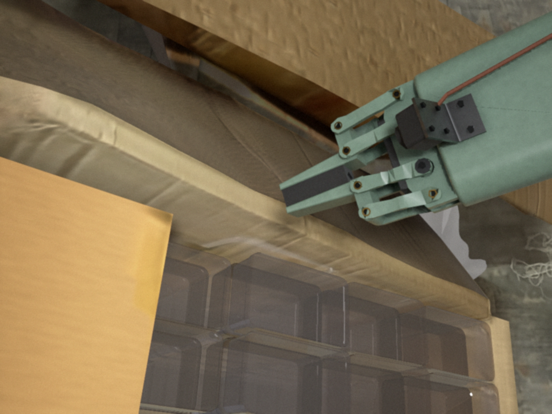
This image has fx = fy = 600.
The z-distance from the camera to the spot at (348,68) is 610 mm.
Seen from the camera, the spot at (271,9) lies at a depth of 564 mm.
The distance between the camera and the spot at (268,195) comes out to 555 mm.
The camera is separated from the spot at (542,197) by 822 mm.
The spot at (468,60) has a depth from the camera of 386 mm.
